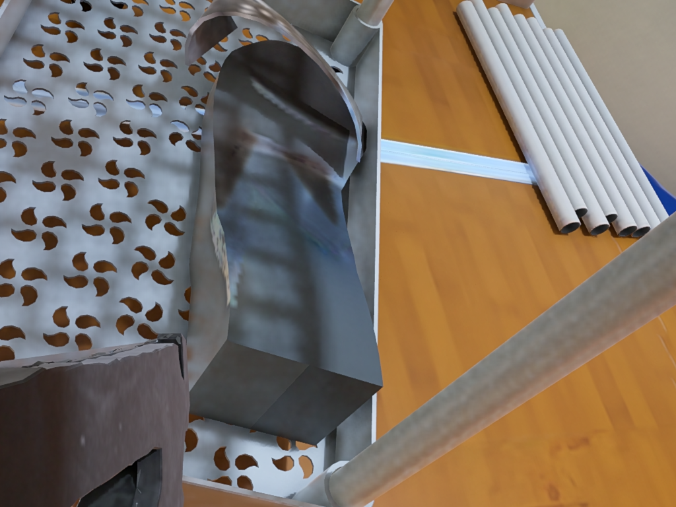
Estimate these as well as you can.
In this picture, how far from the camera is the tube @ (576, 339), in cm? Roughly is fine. 17 centimetres.
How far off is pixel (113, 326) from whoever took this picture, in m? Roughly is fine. 0.30 metres.
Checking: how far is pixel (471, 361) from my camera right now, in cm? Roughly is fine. 44 centimetres.
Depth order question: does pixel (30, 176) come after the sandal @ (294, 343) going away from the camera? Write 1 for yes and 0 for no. 1
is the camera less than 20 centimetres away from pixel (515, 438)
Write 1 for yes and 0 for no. 0
